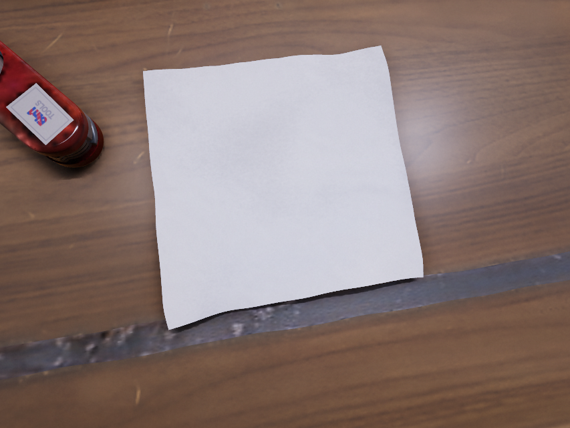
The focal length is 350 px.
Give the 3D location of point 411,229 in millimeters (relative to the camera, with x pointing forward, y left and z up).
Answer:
(200, -75, -9)

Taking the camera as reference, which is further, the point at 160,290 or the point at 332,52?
the point at 332,52

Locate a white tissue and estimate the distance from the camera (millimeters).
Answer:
(286,142), 212 millimeters

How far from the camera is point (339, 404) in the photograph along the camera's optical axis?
0.20 metres

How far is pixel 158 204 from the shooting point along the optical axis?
20.2 centimetres

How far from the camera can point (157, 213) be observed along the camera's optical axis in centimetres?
20.0

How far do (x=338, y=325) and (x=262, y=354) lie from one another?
47 mm

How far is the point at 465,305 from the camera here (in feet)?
0.67

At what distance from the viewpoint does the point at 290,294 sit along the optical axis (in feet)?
0.63

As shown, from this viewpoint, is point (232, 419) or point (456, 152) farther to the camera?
point (456, 152)

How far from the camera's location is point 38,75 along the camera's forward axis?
0.19m

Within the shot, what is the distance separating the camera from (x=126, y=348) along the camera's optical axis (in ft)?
0.65

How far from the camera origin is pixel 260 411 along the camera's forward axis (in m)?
0.19

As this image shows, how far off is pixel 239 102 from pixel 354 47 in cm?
8.3

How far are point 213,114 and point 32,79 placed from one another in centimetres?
9.1

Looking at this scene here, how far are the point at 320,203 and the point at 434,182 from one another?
0.07 m

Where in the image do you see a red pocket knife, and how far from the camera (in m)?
[15,88], 0.185 m

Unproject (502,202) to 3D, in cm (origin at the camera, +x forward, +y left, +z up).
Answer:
(21.2, -13.8, 0.7)
